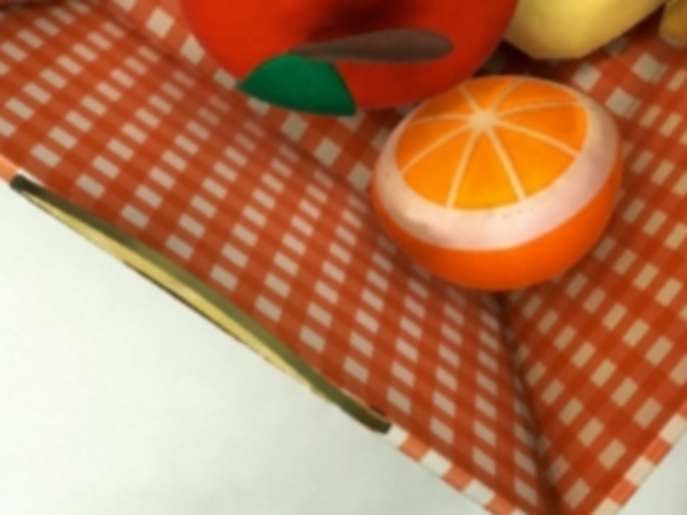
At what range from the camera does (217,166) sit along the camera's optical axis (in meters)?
0.275

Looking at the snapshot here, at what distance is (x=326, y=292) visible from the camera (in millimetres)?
260

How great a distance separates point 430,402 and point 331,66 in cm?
7.2

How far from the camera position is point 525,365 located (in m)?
0.290

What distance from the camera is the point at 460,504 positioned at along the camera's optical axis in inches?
13.62

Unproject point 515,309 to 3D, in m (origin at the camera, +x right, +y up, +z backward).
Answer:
(0.042, -0.013, -0.308)

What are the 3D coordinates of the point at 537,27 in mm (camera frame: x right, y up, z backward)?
(44, 52, -283)

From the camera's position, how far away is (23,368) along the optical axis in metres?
0.332

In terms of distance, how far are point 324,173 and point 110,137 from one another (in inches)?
2.85

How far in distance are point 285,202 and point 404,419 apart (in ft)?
0.216

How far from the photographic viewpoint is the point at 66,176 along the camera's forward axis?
23.1 cm

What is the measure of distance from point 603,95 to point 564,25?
0.041 meters

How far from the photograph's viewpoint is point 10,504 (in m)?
0.339

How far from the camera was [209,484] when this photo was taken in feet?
1.119

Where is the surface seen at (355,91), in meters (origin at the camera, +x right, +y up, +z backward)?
(0.002, 0.036, -0.262)

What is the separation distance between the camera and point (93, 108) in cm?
26.0
